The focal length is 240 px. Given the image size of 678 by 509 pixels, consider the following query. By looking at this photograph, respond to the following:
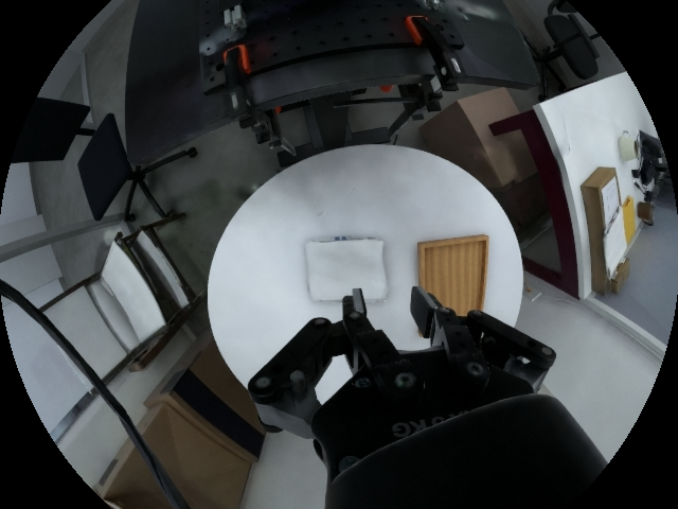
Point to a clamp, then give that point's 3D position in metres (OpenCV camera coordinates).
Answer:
(434,44), at (0.094, -0.207, 0.151)

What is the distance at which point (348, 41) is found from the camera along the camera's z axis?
0.575ft

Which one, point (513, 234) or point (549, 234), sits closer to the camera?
point (513, 234)

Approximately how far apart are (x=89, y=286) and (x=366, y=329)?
1.300 metres

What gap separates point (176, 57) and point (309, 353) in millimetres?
371

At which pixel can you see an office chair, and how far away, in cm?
[105,172], 69.5 cm

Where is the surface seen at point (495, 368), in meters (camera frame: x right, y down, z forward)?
(0.063, 0.046, 0.072)

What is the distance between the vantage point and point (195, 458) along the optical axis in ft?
1.861

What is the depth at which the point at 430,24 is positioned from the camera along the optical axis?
148 mm

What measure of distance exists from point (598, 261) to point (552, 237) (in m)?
0.734

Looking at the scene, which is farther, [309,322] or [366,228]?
[366,228]

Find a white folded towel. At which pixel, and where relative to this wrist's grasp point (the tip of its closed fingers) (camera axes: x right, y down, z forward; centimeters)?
(323, 257), offset (-6.6, -2.8, 32.8)

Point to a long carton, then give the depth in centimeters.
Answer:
(593, 181), 39.5 centimeters

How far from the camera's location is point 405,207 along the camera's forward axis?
485 millimetres

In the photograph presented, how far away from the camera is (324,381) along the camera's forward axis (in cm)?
61.1

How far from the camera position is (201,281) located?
132.9 centimetres

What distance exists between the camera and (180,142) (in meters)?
0.222

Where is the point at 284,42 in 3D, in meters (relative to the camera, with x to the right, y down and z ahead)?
(-0.058, -0.226, 0.175)

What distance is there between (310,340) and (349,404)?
3.9 cm

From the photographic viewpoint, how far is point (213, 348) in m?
1.036

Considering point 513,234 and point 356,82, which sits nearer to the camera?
point 356,82
